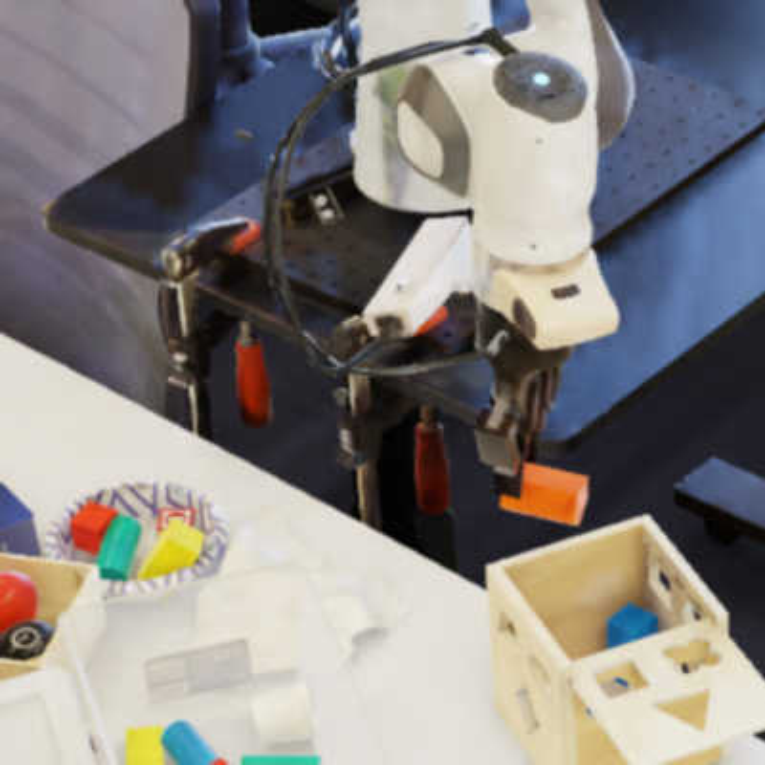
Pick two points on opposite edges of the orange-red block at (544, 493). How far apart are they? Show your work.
Actual size ≈ 3.9 cm
Endpoints: (539, 517), (551, 468)
Size in pixels = √((551 − 539)² + (517 − 468)²) = 50 px
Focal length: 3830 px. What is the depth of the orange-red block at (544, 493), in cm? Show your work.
Depth = focal length × actual size ÷ size in pixels = 3830 × 3.9 ÷ 50 = 298.7 cm
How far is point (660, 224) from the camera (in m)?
3.318
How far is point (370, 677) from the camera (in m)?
3.065
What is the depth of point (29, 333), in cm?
384.0
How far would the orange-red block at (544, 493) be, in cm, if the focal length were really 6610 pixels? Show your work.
Depth = focal length × actual size ÷ size in pixels = 6610 × 3.9 ÷ 50 = 515.6 cm
